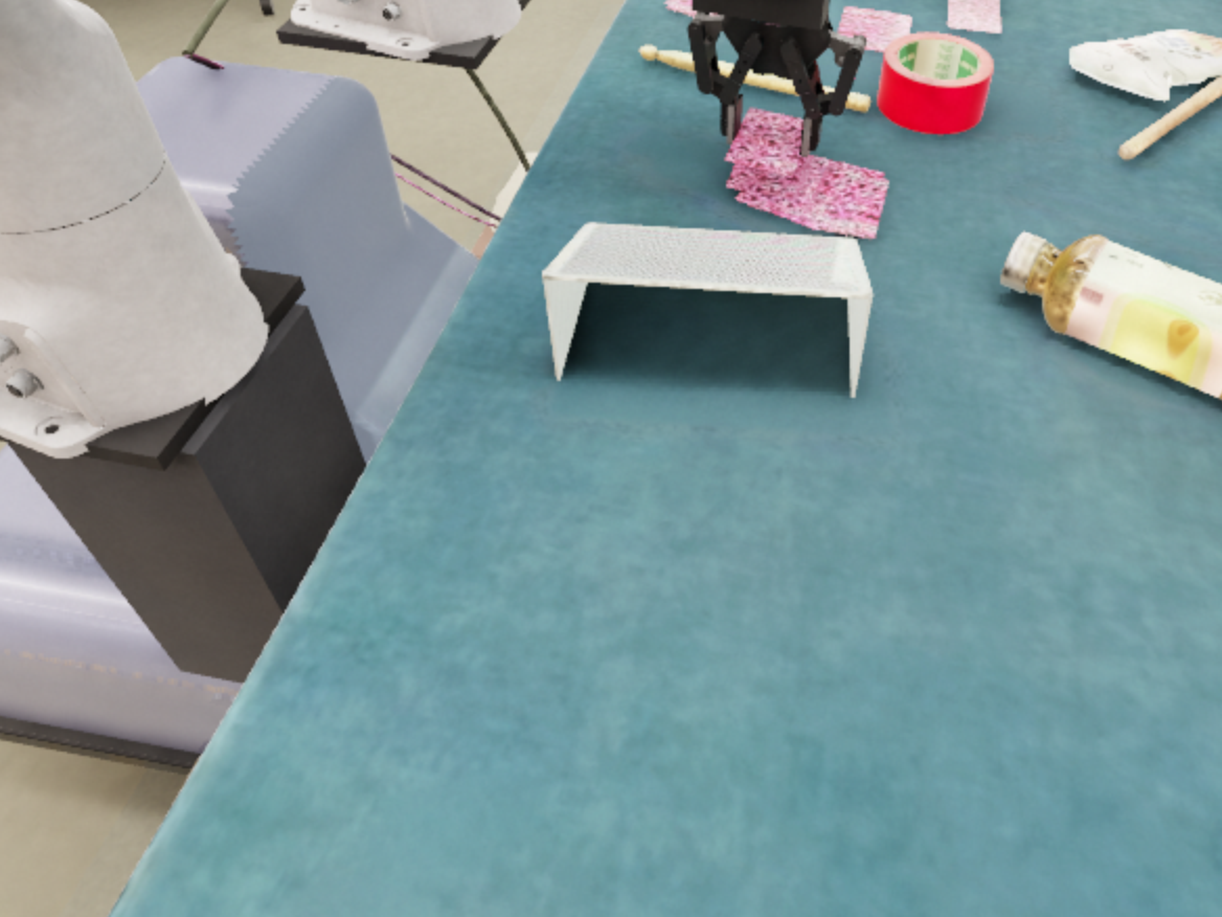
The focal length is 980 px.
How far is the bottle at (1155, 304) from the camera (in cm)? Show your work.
Actual size ≈ 7.0 cm
Edge pixels: (1132, 360), (1171, 266)
Size in the image = √((1171 − 1132)² + (360 − 266)²) = 102 px
Distance = focal length × actual size / size in the image = 980 × 7.0 / 102 = 67.3 cm
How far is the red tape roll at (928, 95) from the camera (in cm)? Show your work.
Actual size ≈ 9.7 cm
Edge pixels: (881, 72), (987, 93)
Size in the image = √((987 − 881)² + (93 − 72)²) = 108 px
Distance = focal length × actual size / size in the image = 980 × 9.7 / 108 = 88.0 cm
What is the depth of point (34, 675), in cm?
93.5
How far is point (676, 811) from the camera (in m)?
0.46
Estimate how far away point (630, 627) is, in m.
0.53
